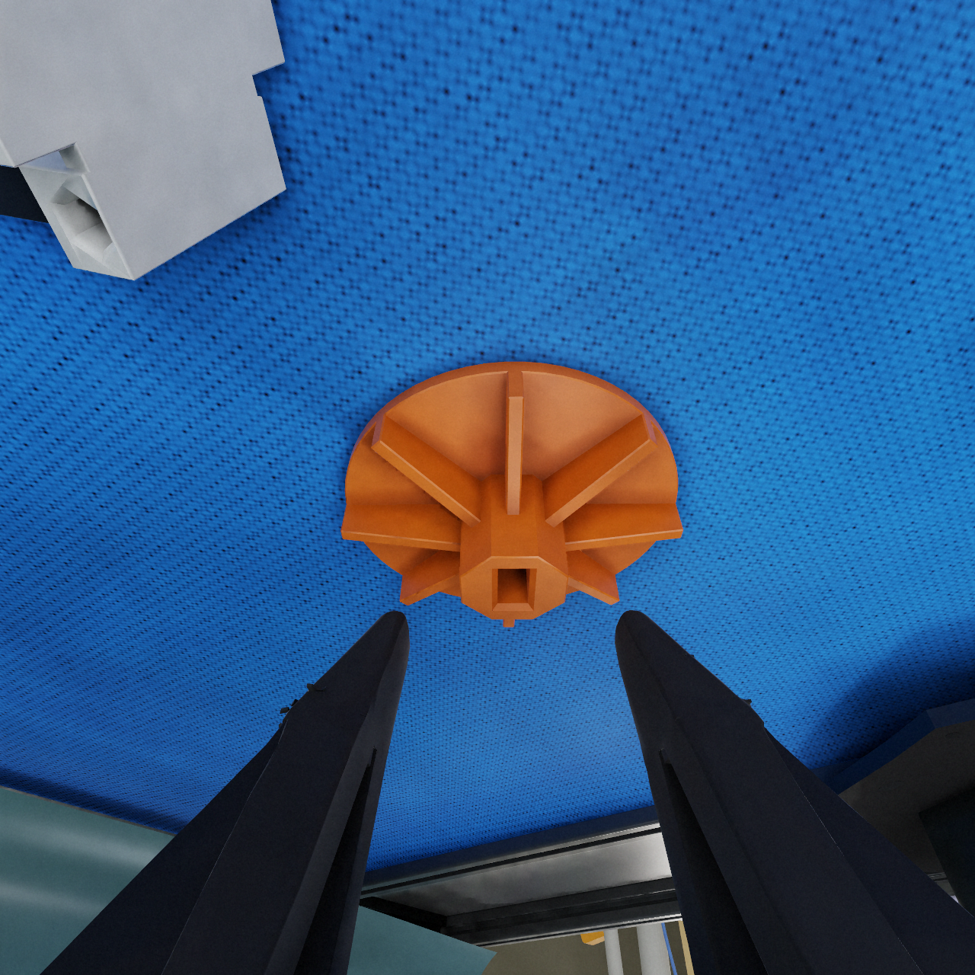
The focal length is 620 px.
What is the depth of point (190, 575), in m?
0.170
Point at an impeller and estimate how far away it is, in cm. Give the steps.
Position in the image: (470, 481)
Endpoints: (340, 530), (673, 455)
Apparent size = √((673 − 340)² + (530 − 455)²) = 341 px
Physical size ≈ 7.4 cm
Depth = focal length × physical size / apparent size = 620 × 7.4 / 341 = 13.5 cm
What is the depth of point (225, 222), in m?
0.082
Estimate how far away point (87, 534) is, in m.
0.158
